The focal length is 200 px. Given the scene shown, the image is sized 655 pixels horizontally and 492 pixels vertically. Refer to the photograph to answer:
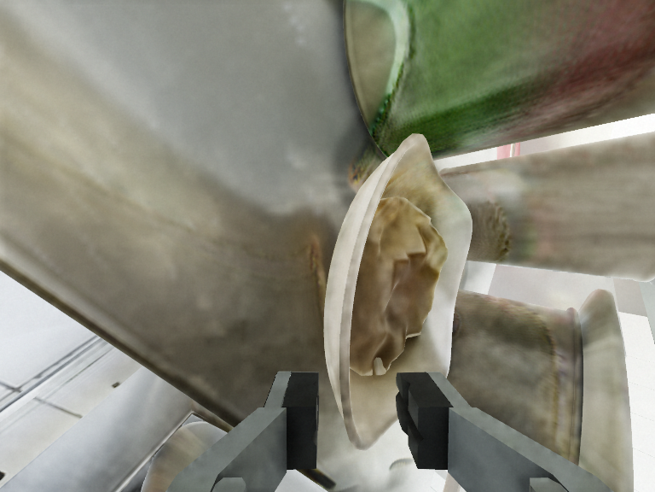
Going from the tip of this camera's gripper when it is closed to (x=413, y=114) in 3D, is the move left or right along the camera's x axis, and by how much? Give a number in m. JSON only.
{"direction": "right", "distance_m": 0.038}

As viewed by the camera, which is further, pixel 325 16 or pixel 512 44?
pixel 325 16

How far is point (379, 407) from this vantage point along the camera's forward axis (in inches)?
4.64

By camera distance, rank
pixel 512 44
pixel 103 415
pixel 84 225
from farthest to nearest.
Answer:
1. pixel 103 415
2. pixel 512 44
3. pixel 84 225

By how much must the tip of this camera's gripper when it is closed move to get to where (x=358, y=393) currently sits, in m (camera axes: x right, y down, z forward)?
(0.007, 0.034, 0.043)

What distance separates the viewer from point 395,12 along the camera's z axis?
3.67 inches

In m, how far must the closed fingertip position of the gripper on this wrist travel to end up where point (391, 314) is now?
0.084

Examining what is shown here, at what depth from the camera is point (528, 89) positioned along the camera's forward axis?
85 millimetres

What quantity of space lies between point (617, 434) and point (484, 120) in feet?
0.565

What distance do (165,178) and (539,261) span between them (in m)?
0.262

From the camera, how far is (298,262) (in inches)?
4.21

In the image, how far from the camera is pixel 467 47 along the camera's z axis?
0.276ft

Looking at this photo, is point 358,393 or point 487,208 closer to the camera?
point 358,393

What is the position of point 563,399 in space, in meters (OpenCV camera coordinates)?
(0.147, 0.095, 0.124)

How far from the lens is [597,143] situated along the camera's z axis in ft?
0.494

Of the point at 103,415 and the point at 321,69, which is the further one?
the point at 103,415

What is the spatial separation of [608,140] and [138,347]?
305mm

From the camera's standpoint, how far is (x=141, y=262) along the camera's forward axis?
0.065m

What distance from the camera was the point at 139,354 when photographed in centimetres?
6.6

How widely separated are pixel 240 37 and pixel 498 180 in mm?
210

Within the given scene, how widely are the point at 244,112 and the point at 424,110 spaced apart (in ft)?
0.309

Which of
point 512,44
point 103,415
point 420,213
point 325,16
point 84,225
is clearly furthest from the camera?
point 103,415

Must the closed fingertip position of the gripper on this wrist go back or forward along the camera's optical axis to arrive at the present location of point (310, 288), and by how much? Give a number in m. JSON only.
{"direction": "forward", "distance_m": 0.041}

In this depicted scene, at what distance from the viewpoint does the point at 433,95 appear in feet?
0.335

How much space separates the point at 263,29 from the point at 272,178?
0.202ft

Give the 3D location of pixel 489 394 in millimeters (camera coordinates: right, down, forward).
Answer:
(118, 108, 145)

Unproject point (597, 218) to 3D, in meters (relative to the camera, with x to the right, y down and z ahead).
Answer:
(0.183, -0.019, 0.135)
